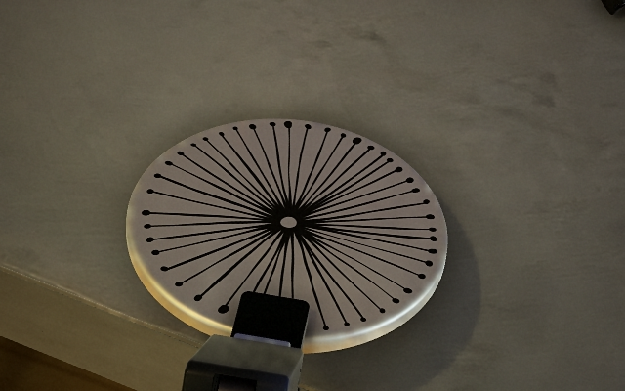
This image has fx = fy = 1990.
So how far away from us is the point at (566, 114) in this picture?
70.1 cm
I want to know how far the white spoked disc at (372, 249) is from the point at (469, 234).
5.8 cm
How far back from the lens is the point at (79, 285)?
67.2 cm
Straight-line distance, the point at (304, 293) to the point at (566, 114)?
13.7 cm
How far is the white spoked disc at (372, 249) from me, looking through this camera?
63.6 cm
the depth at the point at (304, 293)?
61.9 cm
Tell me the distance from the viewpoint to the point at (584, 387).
65.9 cm
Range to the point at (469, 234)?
68.2 cm
